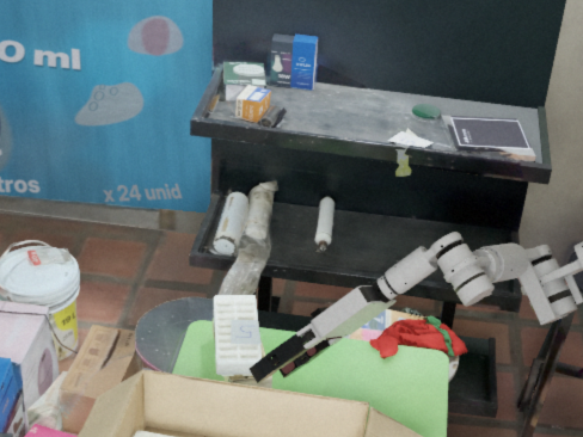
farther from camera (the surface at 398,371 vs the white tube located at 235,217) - the white tube located at 235,217
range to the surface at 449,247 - 2.0 m
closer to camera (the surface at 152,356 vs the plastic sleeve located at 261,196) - the surface at 152,356
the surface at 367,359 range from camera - 2.6 m
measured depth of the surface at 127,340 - 3.3 m
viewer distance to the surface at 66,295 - 3.4 m
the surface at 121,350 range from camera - 3.2 m
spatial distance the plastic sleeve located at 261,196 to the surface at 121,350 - 0.6 m
